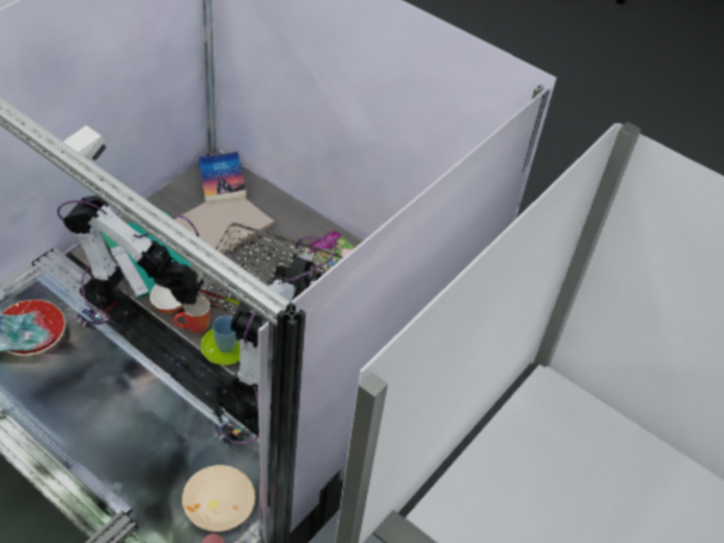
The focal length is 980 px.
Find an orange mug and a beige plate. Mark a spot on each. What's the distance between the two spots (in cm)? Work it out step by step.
Orange mug: at (195, 316), depth ≈ 298.5 cm
Beige plate: at (213, 498), depth ≈ 268.2 cm
Gap in the image plane ≈ 48.8 cm
Depth gap = 298.5 - 268.2 = 30.3 cm
Total distance = sqrt(gap in the image plane^2 + depth gap^2) = sqrt(48.8^2 + 30.3^2) = 57.4 cm
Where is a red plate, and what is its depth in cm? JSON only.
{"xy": [55, 318], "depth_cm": 305.6}
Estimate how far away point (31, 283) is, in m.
3.171
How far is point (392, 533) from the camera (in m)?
2.643
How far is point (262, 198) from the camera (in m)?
3.490
